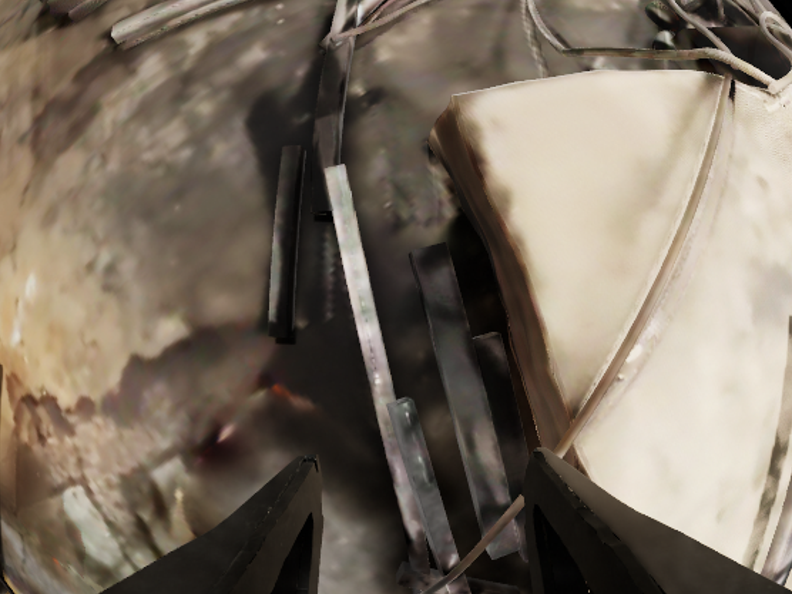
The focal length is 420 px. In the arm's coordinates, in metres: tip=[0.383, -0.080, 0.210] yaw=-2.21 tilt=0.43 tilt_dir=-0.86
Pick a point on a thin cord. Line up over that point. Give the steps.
Thin cord: at (349, 33)
Going straight down, the gripper lands at: (387, 363)
Error right in the picture ~ -0.026 m
Error up in the picture ~ 0.261 m
Picture right, in the arm's axes = (cos(yaw), sin(yaw)) = (cos(-2.21), sin(-2.21)) = (-0.597, -0.803)
Picture up, in the arm's axes = (-sin(yaw), cos(yaw)) = (0.803, -0.597)
Move = error right * picture right + error up * picture up = -0.026 * (-0.597, -0.803) + 0.261 * (0.803, -0.597) = (0.225, -0.135) m
Goal = tip + move = (0.383, -0.080) + (0.225, -0.135) = (0.608, -0.215) m
Length of the move = sqrt(0.225**2 + (-0.135)**2) = 0.262 m
Already lined up (within 0.02 m)? 0.262 >= 0.02, so no
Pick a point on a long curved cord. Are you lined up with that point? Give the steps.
Long curved cord: at (547, 33)
Going straight down, the gripper lands at: (387, 363)
Error right in the picture ~ 0.136 m
Error up in the picture ~ 0.267 m
Picture right, in the arm's axes = (cos(yaw), sin(yaw)) = (cos(-2.21), sin(-2.21)) = (-0.597, -0.803)
Picture up, in the arm's axes = (-sin(yaw), cos(yaw)) = (0.803, -0.597)
Move = error right * picture right + error up * picture up = 0.136 * (-0.597, -0.803) + 0.267 * (0.803, -0.597) = (0.133, -0.269) m
Goal = tip + move = (0.383, -0.080) + (0.133, -0.269) = (0.516, -0.349) m
Length of the move = sqrt(0.133**2 + (-0.269)**2) = 0.300 m
Lined up (within 0.02 m)? 0.300 >= 0.02, so no
